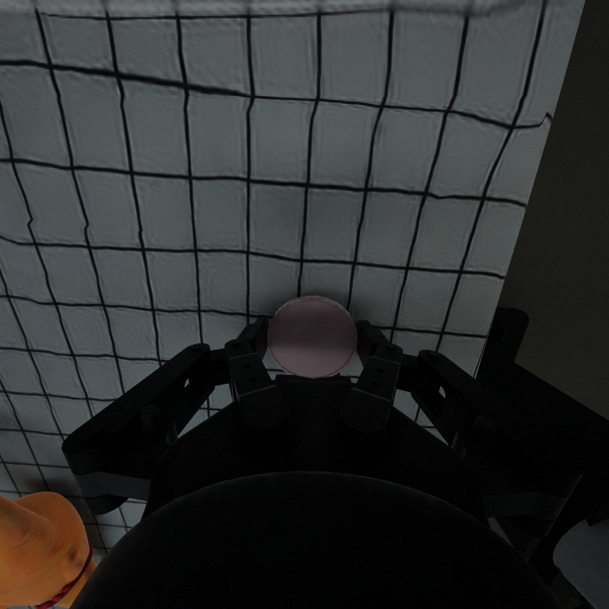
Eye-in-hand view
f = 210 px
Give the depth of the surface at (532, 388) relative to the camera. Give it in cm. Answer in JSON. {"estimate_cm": 33.9}
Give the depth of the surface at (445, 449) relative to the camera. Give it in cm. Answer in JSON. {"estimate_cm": 5.8}
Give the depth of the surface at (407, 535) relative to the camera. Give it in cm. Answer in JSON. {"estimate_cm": 2.2}
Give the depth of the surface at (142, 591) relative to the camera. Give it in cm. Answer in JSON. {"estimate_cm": 2.0}
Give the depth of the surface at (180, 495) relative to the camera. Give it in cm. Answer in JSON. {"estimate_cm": 4.6}
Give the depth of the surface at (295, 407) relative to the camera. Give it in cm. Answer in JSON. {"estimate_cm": 7.1}
